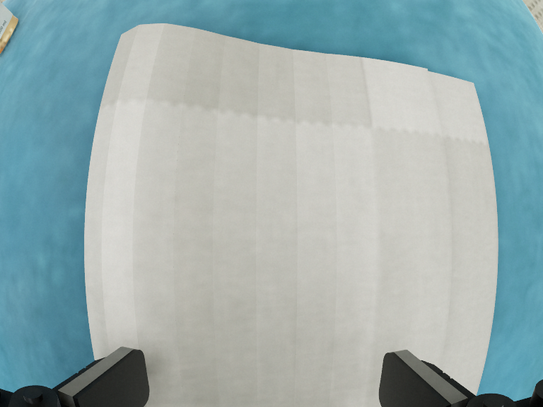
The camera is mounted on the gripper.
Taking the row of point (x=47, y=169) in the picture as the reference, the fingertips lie below it.
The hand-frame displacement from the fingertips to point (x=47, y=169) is 14.7 cm left, 8.8 cm up and 4.8 cm forward.
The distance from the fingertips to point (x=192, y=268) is 5.2 cm.
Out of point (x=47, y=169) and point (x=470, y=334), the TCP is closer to point (x=470, y=334).
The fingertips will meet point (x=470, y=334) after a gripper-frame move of 12.8 cm right, 1.8 cm down and 4.7 cm forward.
